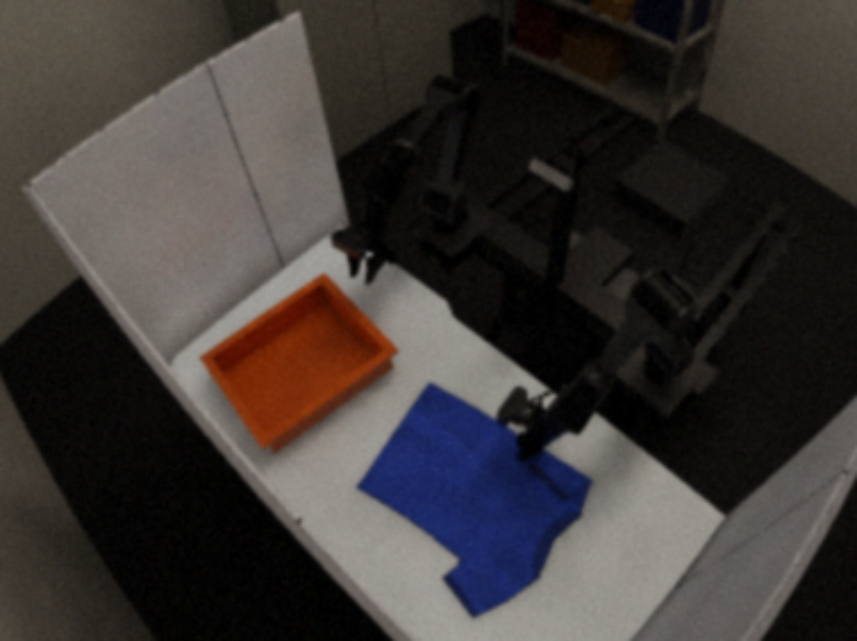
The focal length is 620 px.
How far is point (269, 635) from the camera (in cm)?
178.7
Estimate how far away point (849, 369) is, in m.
2.030
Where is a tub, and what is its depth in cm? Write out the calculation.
Position in the image: (269, 389)
Edges: (234, 407), (364, 313)
Span in the image = sqrt((364 - 234)^2 + (407 - 313)^2) = 160 px
Real span: about 35.0 cm
Distance from the camera = focal length * real span / span in the image = 620 * 35.0 / 160 = 135.6 cm
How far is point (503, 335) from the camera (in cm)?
191.1
